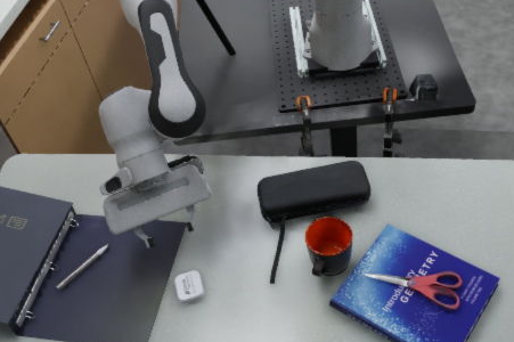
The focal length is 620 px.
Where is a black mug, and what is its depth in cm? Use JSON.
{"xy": [335, 247], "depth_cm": 121.6}
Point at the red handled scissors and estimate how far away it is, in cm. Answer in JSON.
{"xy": [413, 283], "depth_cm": 111.5}
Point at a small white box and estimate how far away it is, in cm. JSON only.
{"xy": [193, 286], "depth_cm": 117.6}
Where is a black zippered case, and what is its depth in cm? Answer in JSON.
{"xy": [337, 192], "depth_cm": 125.2}
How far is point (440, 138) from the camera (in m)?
2.423
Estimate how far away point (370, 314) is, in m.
1.092
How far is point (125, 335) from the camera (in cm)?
113.3
